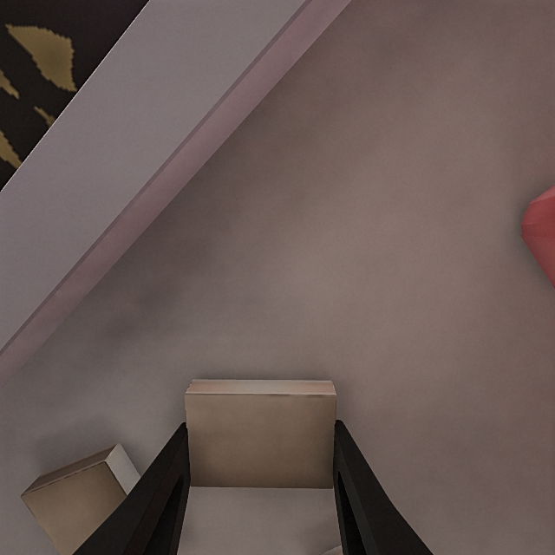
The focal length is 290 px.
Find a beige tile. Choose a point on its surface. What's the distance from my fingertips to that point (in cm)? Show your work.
Where the fingertips would meet: at (261, 431), depth ≈ 11.0 cm
Beige tile: at (234, 449), depth ≈ 10.4 cm
Ahead = object depth − fingertip depth = 10.4 − 11.0 = -0.6 cm
Right of the fingertips ≈ -0.9 cm
Down from the fingertips ≈ 0.4 cm
Distance = √(ahead² + right² + down²) = √((-0.6)² + (-0.9)² + 0.4²) = 1.2 cm
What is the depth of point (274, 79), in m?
0.062
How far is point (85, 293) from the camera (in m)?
0.072
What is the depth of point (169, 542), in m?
0.089
